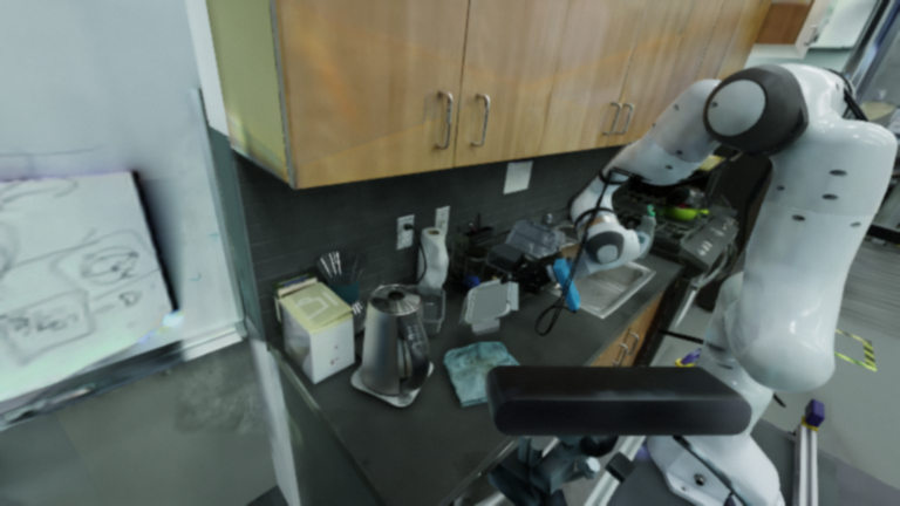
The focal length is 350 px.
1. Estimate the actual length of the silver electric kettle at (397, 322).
close to 25.3 cm
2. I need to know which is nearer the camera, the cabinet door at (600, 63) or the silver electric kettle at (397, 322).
The silver electric kettle is closer.
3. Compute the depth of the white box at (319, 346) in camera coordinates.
The white box at (319, 346) sits about 80.6 cm away.
